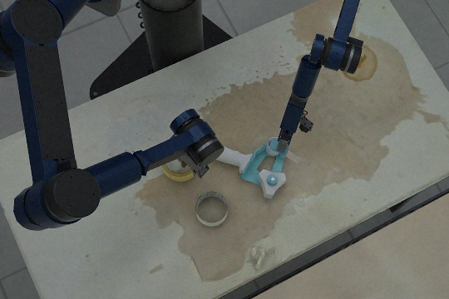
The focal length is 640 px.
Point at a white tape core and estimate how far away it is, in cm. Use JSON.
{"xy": [199, 218], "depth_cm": 160.4}
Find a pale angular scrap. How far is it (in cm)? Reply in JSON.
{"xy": [259, 254], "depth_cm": 161.1}
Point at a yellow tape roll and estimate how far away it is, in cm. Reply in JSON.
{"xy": [177, 176], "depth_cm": 162.2}
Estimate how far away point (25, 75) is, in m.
0.99
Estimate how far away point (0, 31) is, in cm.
102.4
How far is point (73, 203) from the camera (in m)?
0.93
